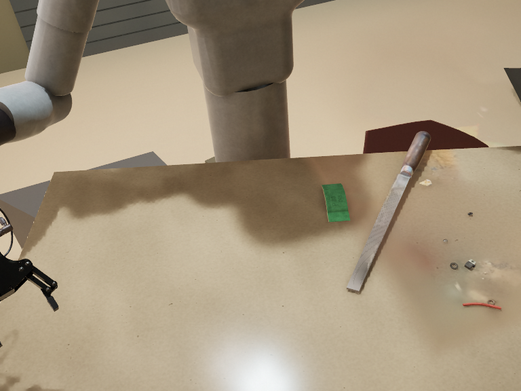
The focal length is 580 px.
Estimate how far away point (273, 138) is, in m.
1.187
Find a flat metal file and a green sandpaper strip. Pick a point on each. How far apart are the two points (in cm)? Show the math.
Flat metal file: pixel (406, 169), depth ≈ 103.6 cm
Green sandpaper strip: pixel (338, 196), depth ≈ 102.5 cm
Difference across the image ≈ 13.3 cm
Depth difference = 103.6 - 102.5 = 1.1 cm
Total distance = √(difference across the image² + depth difference²) = √(13.3² + 1.1²) = 13.3 cm
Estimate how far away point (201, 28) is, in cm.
98.5
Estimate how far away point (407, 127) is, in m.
1.690
